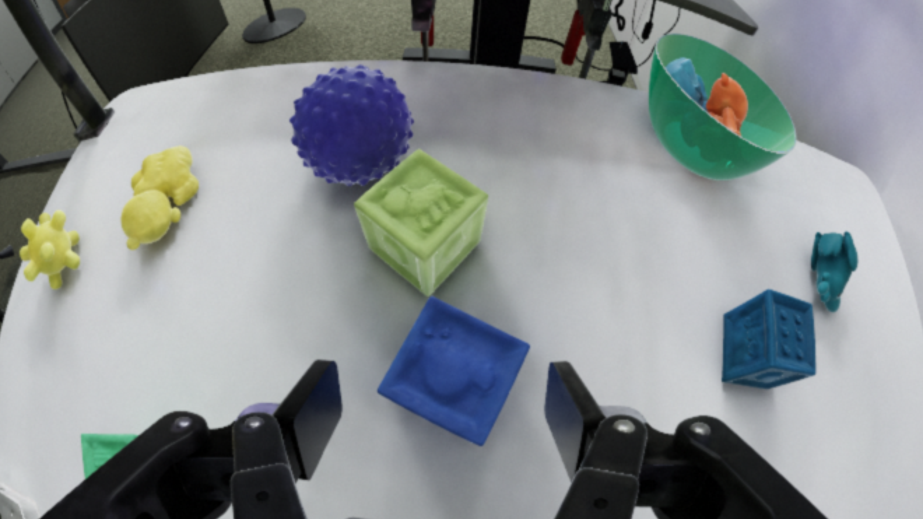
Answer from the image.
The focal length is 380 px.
**What move in the plane normal to the approach direction makes the tool tip face the blue block at (757, 354) head-on in centimeters?**
The offset is 20.2 cm right and 3.2 cm down.

**What forward advance puts the fingertips level with the yellow toy at (167, 181) in centimeters?**
Roughly 13.2 cm ahead of the tips.

**How much must you move, and which ways, to put your fingers on the purple ball at (347, 114) in centimeters?**
The fingertips need to go 5.8 cm left, 11.1 cm up and 9.8 cm forward.

**Given the wrist camera frame, should the end effector be moved up or down to point directly at the yellow toy at (167, 181)?**
Up, as the camera sees it.

**Is the green bowl at (669, 112) further left than the gripper is?**
no

**How far forward of the tool tip is the light green block at (423, 235), along the tool axis in centimeters?**
Roughly 7.7 cm ahead of the tips.

**How far past the fingertips, in the pointing direction, is the green bowl at (669, 112) in centimeters?**
Close to 14.7 cm.

**What is the lateral distance, with direction, from the gripper tips to the light green block at (423, 235) in centimeters?**
1.2 cm left, more or less.

